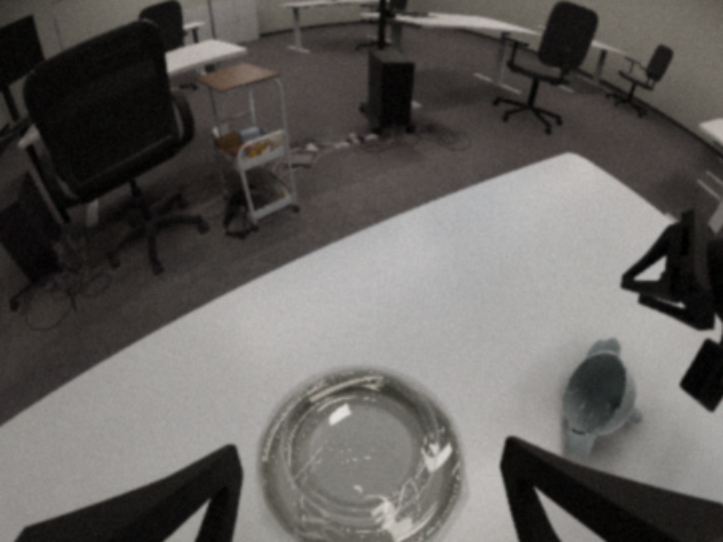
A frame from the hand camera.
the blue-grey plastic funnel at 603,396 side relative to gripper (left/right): right
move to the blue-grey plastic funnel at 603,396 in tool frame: 240 mm to the right, then 96 mm down, then 167 mm forward
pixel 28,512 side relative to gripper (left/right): left
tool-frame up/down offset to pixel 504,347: 67 mm down
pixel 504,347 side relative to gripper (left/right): right
